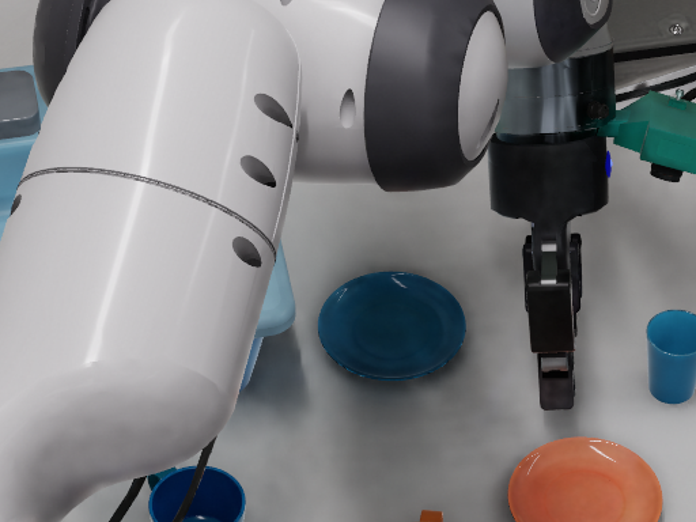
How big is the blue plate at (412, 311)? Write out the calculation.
Physical span ≈ 9.8 cm
Edge pixels: (318, 326), (466, 326)
Apparent span = 466 - 318 = 148 px
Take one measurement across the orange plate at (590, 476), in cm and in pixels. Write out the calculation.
Physical span ≈ 9.7 cm
Edge pixels: (508, 489), (661, 506)
Apparent span = √((661 - 508)² + (506 - 489)²) = 154 px
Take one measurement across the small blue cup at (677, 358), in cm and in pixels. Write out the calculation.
Physical span ≈ 6.2 cm
Edge pixels: (677, 309), (677, 403)
Apparent span = 403 - 309 = 94 px
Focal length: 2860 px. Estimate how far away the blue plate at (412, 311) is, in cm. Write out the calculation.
Depth = focal length · physical span / apparent span = 2860 · 9.8 / 148 = 189.4 cm
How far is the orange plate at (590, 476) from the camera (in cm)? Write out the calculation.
Depth = focal length · physical span / apparent span = 2860 · 9.7 / 154 = 180.1 cm
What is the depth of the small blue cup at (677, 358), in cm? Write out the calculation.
Depth = focal length · physical span / apparent span = 2860 · 6.2 / 94 = 188.6 cm
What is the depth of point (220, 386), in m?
1.14
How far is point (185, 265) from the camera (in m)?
1.13
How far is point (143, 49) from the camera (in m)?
1.16
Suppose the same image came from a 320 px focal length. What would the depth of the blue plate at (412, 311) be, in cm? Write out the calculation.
Depth = focal length · physical span / apparent span = 320 · 9.8 / 148 = 21.2 cm
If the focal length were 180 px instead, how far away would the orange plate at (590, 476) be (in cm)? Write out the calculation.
Depth = focal length · physical span / apparent span = 180 · 9.7 / 154 = 11.3 cm
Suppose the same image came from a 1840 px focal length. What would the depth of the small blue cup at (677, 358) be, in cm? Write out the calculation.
Depth = focal length · physical span / apparent span = 1840 · 6.2 / 94 = 121.4 cm
